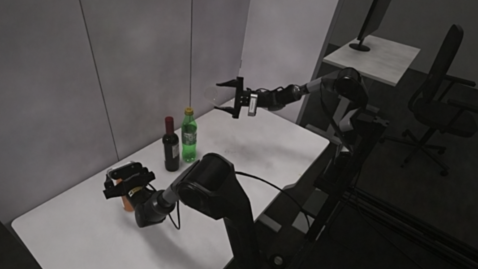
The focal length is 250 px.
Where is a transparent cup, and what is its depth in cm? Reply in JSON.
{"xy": [222, 97], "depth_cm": 91.5}
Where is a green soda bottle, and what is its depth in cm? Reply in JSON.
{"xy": [187, 154], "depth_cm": 102.7}
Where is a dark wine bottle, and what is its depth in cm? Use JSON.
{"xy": [172, 145], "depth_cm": 91.6}
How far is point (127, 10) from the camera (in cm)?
75.4
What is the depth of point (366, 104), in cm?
80.3
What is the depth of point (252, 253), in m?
0.500
